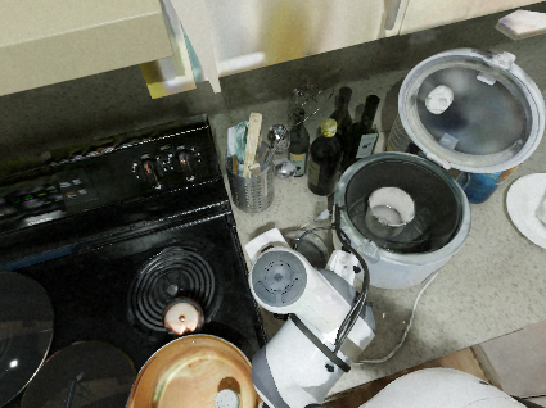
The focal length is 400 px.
How much farther from the viewer is the dark lid near <4, 313> than the spot at <496, 69> in centimeters? Digits only. Answer: 18.2
How much farther from the viewer is the white dish near <538, 185> than the steel ladle near <283, 170> in centimeters? Digits only. Answer: 15.3
How much farther from the viewer is the spot at <301, 172> than the rice cooker near <455, 110> in centimeters? Digits only. Answer: 30.3
Let me know the depth of the dark bottle near <319, 161>. I need it in centimeters. Digits only. Answer: 96.1
how far is it the steel ladle near <283, 170> to the dark bottle near <319, 161>
I need it in centimeters. Digits only. Answer: 9.9
